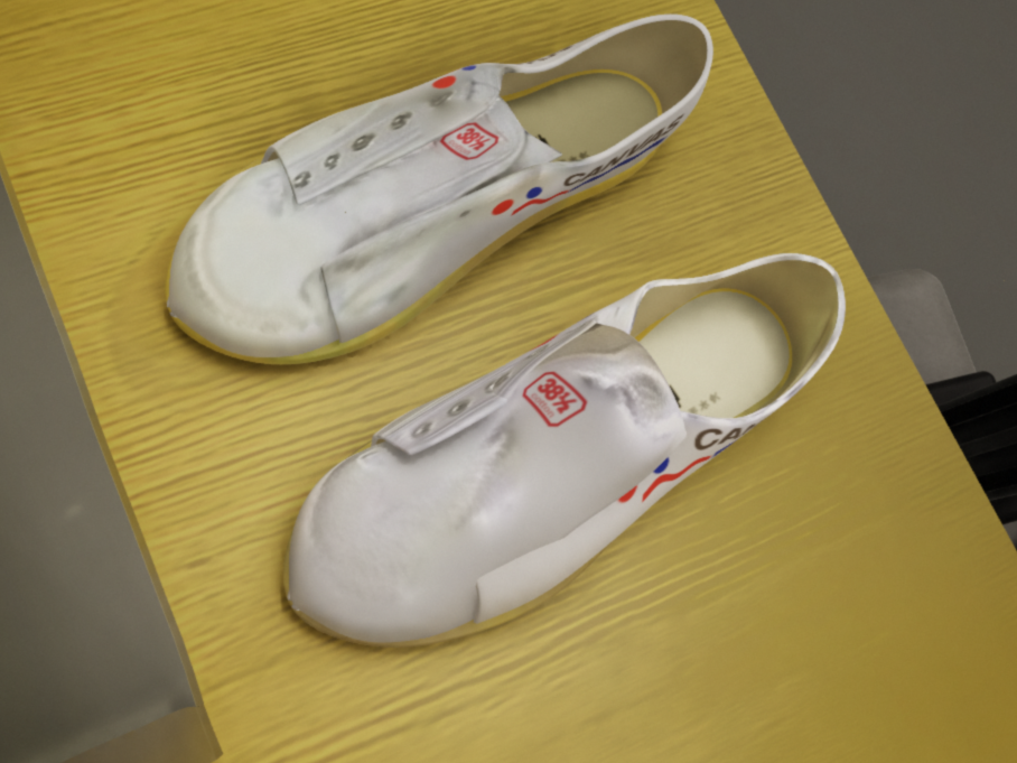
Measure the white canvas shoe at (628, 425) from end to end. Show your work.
Real size ≈ 25.5 cm
Edges: (291, 607), (845, 308)
Size in the image = √((845 - 291)² + (607 - 308)²) = 630 px
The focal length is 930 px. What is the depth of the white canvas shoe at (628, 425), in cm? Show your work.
Distance = focal length × real size / size in the image = 930 × 25.5 / 630 = 37.6 cm
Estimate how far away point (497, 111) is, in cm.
37.2
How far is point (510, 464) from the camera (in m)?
0.343
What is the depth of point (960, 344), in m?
1.101
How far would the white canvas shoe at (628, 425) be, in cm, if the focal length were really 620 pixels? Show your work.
Distance = focal length × real size / size in the image = 620 × 25.5 / 630 = 25.1 cm
